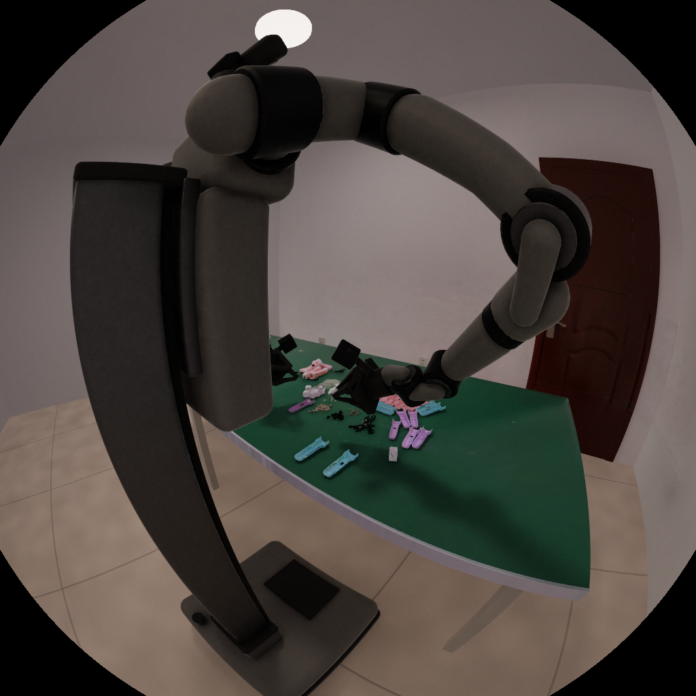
sensor-to-pixel (x=141, y=452) distance	0.23 m
depth of pixel (x=207, y=390)	0.29 m
pixel (x=179, y=416) depth estimate	0.28 m
pixel (x=538, y=500) rearward offset from pixel (x=224, y=334)	0.10 m
nearer to lens (pixel (x=344, y=111) / pixel (x=376, y=507))	pixel (x=344, y=111)
est. distance pixel (x=224, y=334) to pixel (x=538, y=500)	0.58 m
